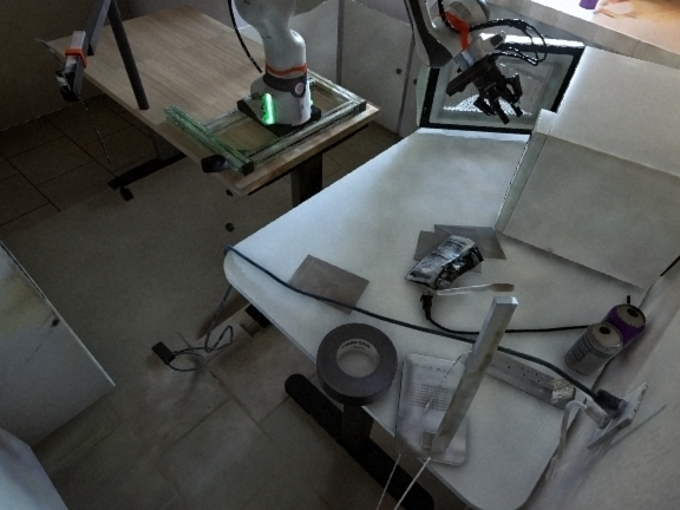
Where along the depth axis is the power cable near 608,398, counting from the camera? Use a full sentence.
In this image, the depth of the power cable near 608,398 is roughly 59.7 cm.

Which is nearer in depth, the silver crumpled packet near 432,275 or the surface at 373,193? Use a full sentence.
In the depth comparison of the silver crumpled packet near 432,275 and the surface at 373,193, the closer one is the silver crumpled packet near 432,275.

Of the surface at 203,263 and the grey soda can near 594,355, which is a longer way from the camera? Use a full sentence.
Between the grey soda can near 594,355 and the surface at 203,263, the one that lies farther from the camera is the surface at 203,263.

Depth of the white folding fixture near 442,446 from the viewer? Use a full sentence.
From the lens, the white folding fixture near 442,446 is about 74.1 cm away.

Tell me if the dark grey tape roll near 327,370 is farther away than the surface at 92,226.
nope

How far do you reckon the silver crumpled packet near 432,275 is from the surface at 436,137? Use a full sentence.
Taking depth into account, the silver crumpled packet near 432,275 and the surface at 436,137 are 61.3 cm apart.

